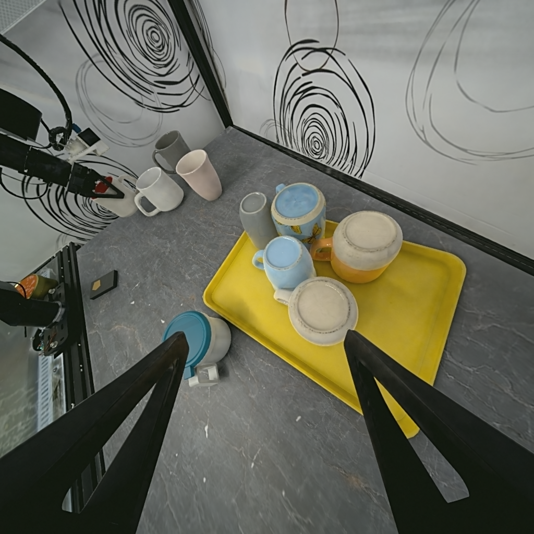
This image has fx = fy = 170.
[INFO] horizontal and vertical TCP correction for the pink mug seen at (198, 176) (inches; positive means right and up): (-6.1, 2.4)
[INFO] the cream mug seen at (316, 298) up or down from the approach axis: down
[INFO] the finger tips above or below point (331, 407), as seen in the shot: above
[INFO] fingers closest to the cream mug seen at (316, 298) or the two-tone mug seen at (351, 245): cream mug
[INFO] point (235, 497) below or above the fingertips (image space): below
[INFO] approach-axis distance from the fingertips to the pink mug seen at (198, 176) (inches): 16.1
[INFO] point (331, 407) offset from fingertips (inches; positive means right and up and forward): (3.7, -8.4, 1.7)
